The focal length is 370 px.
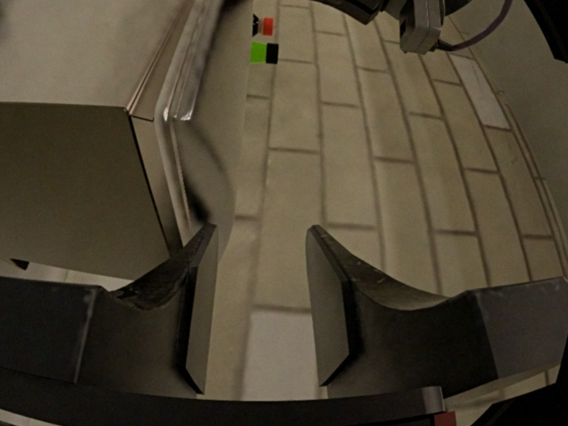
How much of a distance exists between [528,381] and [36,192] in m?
0.492

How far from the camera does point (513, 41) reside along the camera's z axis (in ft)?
1.899

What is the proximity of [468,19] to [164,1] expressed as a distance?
2.836 feet

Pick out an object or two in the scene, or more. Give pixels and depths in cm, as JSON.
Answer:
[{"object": "silver metallic box", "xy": [195, 101], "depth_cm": 10.9}]

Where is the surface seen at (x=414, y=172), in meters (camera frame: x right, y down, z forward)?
(0.179, -0.053, 0.490)

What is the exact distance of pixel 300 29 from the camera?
0.658 metres

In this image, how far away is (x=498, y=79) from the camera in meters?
0.646

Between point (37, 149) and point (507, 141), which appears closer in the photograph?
point (37, 149)

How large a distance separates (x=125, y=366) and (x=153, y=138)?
0.768 feet

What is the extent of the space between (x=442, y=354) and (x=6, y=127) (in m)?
0.134

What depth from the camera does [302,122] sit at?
0.517 m

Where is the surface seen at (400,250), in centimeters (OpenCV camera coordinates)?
(13.6, 4.6, 42.3)

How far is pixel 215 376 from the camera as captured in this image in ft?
1.082

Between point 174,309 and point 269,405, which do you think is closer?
point 269,405

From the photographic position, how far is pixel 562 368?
0.013 meters

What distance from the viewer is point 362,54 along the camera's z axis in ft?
2.070

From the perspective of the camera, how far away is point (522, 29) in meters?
0.542

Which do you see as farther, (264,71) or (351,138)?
(264,71)
